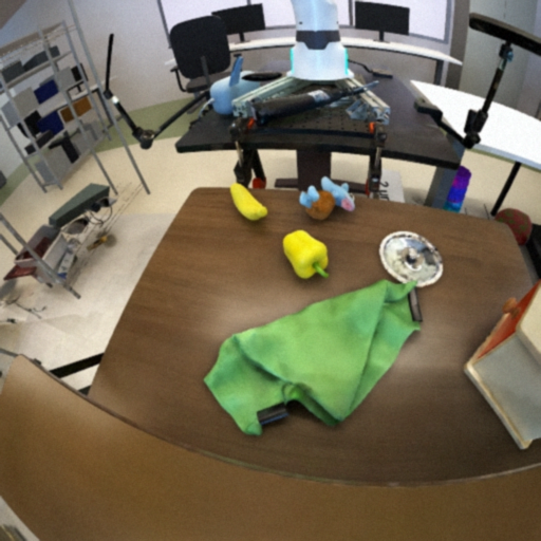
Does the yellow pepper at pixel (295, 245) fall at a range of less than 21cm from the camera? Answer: no
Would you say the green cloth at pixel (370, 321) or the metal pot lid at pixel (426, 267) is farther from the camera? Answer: the metal pot lid
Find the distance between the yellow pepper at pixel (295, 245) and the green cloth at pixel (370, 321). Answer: 12.8cm
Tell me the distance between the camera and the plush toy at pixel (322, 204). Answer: 37.4cm
